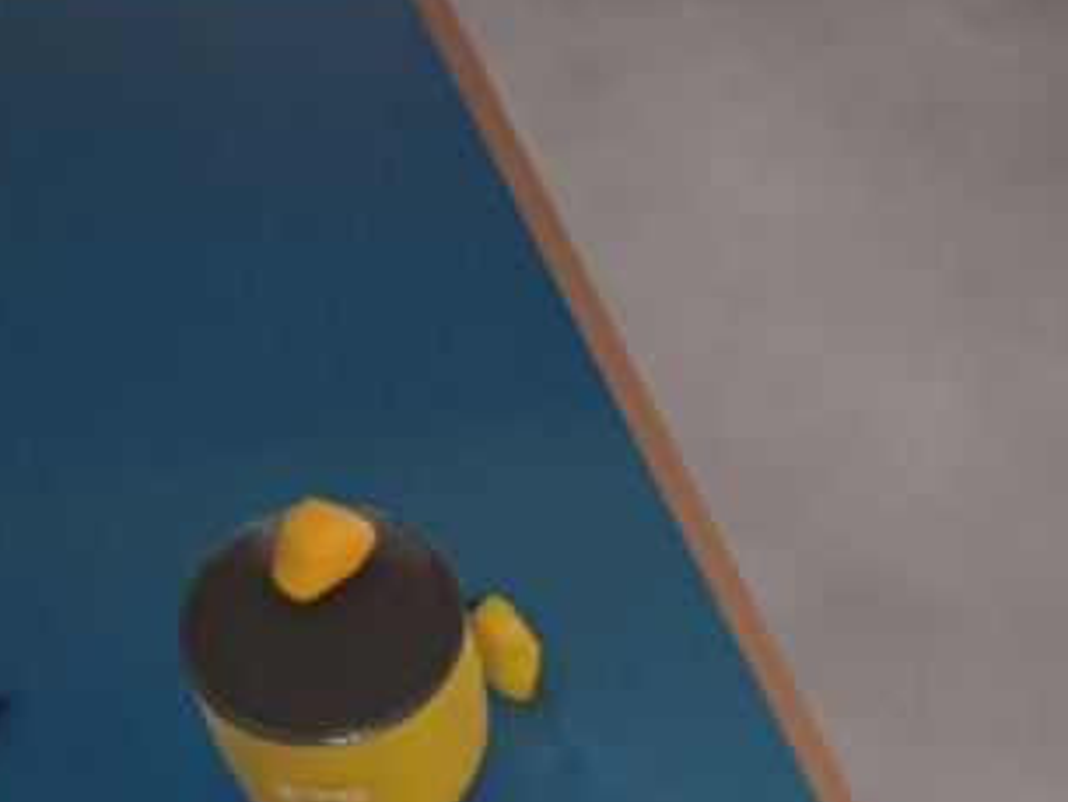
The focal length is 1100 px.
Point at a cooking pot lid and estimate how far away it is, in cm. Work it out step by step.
Position in the image: (264, 621)
Endpoints: (234, 710), (409, 536)
Span in pixels = √((409 - 234)² + (710 - 536)²) = 247 px
True span ≈ 12.6 cm
Distance = focal length · true span / span in pixels = 1100 · 12.6 / 247 = 56.1 cm
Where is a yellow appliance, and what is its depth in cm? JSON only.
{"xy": [421, 765], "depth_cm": 55.8}
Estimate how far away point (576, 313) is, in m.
0.886
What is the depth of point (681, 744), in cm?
66.8
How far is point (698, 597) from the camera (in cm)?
73.3
